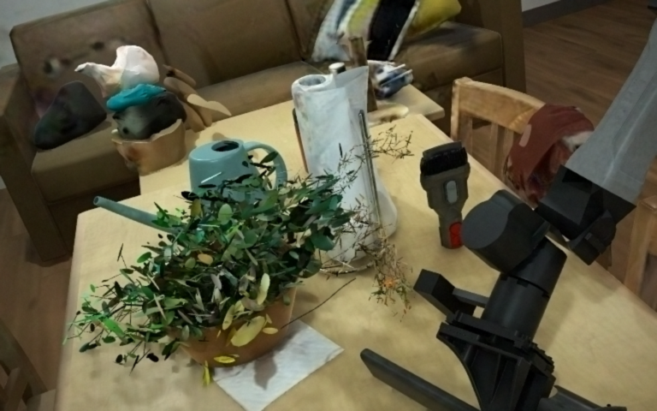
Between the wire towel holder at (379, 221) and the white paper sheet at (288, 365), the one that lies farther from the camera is the wire towel holder.
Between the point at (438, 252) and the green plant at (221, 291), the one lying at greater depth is the point at (438, 252).
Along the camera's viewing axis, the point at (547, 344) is 82.3 centimetres out.
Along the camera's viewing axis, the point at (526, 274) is 70.7 centimetres out.
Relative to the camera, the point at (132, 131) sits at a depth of 231.2 centimetres.
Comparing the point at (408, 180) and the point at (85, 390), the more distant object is the point at (408, 180).
